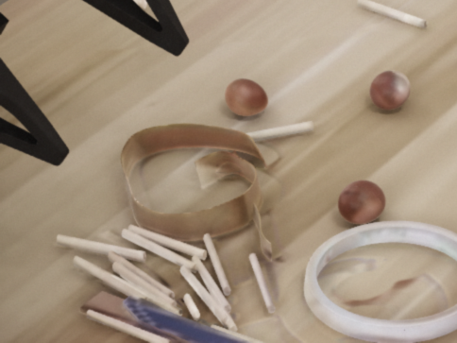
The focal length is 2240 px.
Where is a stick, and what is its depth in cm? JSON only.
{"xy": [146, 244], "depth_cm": 116.4}
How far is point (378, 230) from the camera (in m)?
1.17
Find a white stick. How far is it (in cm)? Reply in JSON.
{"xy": [273, 133], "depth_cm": 125.6}
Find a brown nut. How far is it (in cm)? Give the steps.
Pixel: (369, 208)
Opposite edges: (338, 202), (386, 202)
Apparent size = 386 − 338 = 48 px
Actual size ≈ 2.6 cm
Distance from the camera = focal length × actual size ÷ apparent size = 2240 × 2.6 ÷ 48 = 121.3 cm
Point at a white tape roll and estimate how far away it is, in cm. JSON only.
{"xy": [327, 313], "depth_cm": 110.9}
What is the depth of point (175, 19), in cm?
116.1
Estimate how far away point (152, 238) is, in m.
1.17
